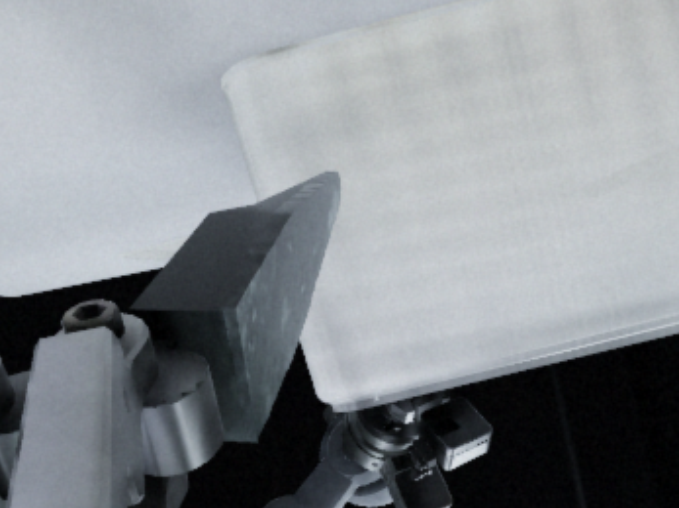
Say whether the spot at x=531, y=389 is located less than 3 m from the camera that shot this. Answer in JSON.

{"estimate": true}

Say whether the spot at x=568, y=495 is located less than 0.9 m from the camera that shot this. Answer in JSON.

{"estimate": false}

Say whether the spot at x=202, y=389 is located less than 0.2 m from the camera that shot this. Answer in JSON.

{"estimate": true}

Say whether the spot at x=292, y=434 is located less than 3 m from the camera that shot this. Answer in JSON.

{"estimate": true}

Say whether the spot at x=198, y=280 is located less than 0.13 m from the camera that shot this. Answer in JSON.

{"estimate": true}

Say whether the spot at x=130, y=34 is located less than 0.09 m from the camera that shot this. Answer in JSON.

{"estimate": false}

